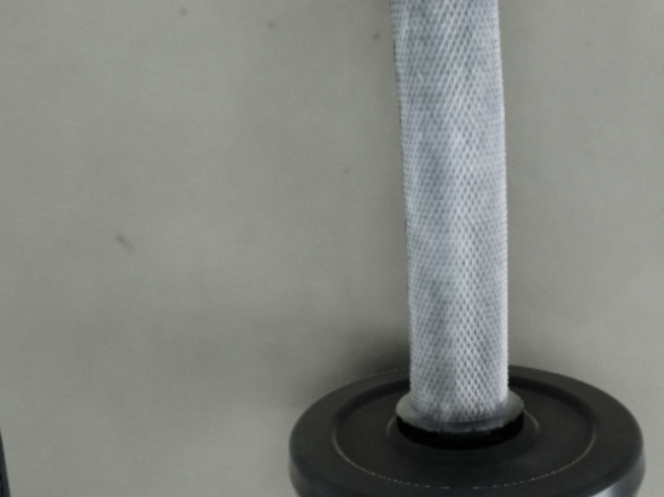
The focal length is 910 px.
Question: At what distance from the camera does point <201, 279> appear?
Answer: 0.271 m

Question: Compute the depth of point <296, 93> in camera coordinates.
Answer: 0.262 m

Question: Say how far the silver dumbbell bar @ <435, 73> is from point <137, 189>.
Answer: 0.101 m

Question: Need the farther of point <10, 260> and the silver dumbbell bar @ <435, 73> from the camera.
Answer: point <10, 260>

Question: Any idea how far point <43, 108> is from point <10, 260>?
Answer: 0.045 m

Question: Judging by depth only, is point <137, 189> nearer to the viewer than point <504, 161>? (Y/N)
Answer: N

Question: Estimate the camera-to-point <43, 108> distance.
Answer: 0.257 m

